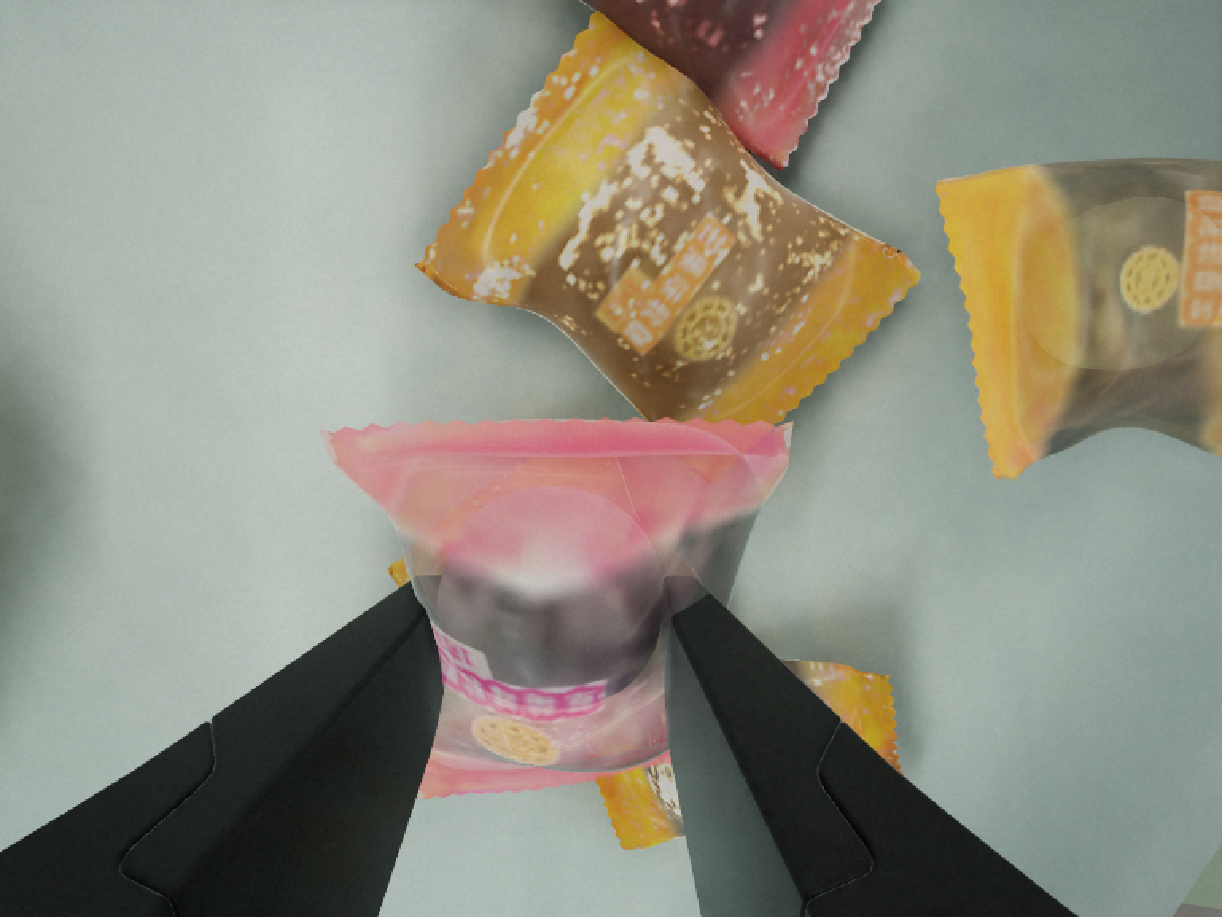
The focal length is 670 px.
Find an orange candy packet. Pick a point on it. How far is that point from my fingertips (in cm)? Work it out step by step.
Where the fingertips would meet: at (554, 608), depth ~ 9.3 cm
Orange candy packet: at (614, 238), depth ~ 10.1 cm
Forward = object depth - fingertip depth = 10.1 - 9.3 = 0.8 cm
Right of the fingertips ~ 0.8 cm
Down from the fingertips ~ -5.4 cm
Straight-line distance = sqrt(forward**2 + right**2 + down**2) = sqrt(0.8**2 + 0.8**2 + (-5.4)**2) = 5.5 cm
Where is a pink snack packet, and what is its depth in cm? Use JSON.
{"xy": [583, 581], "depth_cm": 7.3}
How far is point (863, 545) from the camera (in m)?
0.150
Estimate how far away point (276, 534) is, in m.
0.151
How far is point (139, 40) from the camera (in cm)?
11.9
